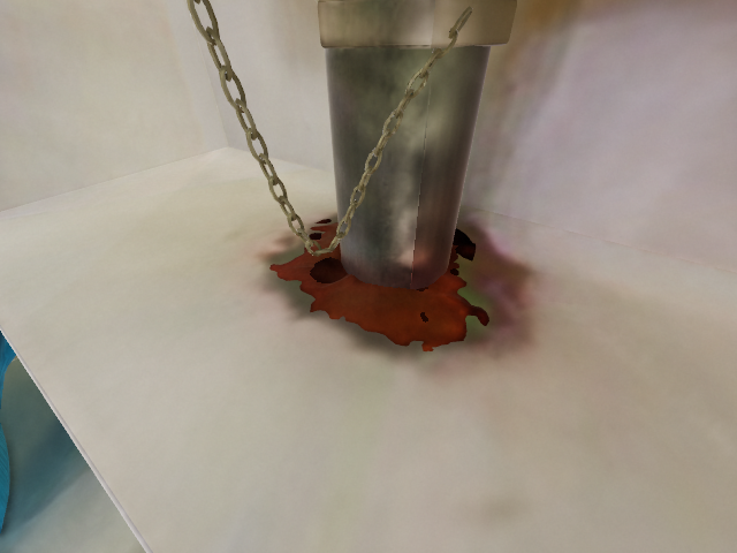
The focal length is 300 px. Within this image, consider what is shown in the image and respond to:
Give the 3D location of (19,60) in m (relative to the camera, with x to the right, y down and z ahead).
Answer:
(-0.291, -0.180, 0.250)

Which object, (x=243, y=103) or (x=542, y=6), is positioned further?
(x=542, y=6)

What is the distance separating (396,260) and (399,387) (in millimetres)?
66

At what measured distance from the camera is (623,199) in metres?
0.20

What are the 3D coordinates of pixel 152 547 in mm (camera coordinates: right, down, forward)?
(-65, 82, 90)

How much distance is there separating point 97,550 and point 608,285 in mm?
708

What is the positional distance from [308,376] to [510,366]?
9.3 cm

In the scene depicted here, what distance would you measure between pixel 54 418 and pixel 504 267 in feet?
2.78

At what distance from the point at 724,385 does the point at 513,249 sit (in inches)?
4.66

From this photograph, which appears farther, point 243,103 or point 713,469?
point 713,469

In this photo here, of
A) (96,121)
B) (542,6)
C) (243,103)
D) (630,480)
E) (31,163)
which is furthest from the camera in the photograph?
(96,121)

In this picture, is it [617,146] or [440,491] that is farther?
[617,146]

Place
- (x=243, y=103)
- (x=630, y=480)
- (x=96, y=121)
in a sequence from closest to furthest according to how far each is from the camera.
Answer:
(x=243, y=103) → (x=630, y=480) → (x=96, y=121)

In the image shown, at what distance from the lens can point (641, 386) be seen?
130 millimetres

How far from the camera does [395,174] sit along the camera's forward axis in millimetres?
134

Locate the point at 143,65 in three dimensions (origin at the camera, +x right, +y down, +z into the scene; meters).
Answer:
(-0.238, -0.223, 0.316)

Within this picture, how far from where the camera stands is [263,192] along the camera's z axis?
0.29 meters

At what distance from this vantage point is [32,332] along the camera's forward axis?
0.16 metres

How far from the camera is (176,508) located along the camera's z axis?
0.321ft

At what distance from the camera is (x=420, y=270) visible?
170mm

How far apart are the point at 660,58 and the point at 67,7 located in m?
0.45

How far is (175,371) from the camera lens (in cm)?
13.8

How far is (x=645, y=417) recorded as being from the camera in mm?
119
